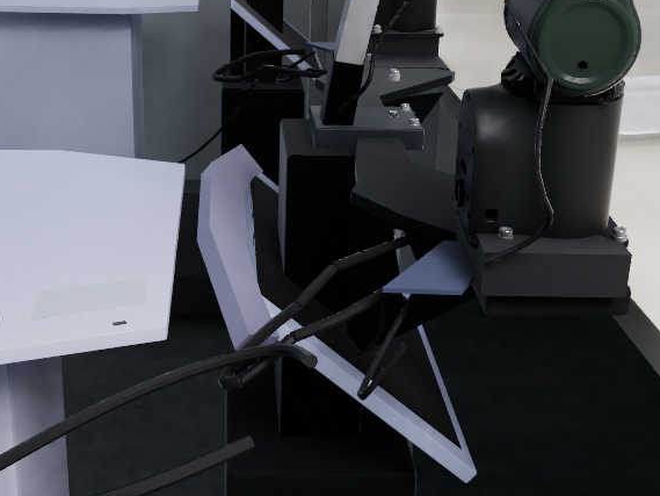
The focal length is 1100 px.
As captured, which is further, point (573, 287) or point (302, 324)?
point (302, 324)

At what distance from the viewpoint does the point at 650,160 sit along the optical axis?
3.166 ft

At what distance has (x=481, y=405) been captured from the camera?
2050 millimetres

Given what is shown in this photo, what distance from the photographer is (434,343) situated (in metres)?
2.28

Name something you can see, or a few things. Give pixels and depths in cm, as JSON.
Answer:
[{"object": "black cables", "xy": [290, 313], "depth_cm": 68.8}]

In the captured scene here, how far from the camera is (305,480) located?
95.8 centimetres

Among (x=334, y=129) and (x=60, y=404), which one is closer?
(x=334, y=129)

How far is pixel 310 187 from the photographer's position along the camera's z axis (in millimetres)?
919

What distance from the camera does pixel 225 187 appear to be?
102.1cm

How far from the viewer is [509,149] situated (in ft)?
2.08

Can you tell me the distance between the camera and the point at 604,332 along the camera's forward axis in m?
2.36

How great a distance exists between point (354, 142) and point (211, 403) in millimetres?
1174

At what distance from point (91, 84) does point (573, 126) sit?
167.5cm

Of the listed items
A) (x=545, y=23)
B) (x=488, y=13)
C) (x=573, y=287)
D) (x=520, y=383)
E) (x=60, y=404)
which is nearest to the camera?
(x=545, y=23)

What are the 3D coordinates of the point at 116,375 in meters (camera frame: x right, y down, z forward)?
(-0.409, 0.245, 2.098)

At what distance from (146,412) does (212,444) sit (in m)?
0.16

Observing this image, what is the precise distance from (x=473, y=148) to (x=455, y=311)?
1.81m

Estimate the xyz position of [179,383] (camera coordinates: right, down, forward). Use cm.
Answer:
(-28.6, 25.8, 207.9)
